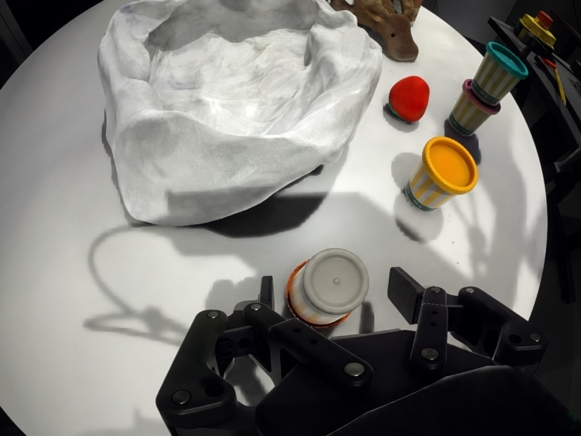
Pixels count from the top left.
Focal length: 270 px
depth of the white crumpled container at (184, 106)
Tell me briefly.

Approximately 0.248 metres.

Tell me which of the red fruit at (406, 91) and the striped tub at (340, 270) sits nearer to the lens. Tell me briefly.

The striped tub is nearer.

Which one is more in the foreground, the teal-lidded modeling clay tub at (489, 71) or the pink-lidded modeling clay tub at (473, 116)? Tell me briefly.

Closer: the teal-lidded modeling clay tub

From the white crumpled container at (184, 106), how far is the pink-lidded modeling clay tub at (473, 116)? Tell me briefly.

The distance is about 0.307 metres.

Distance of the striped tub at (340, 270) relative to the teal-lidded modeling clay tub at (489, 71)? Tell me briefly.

Best guess: 0.241 metres.

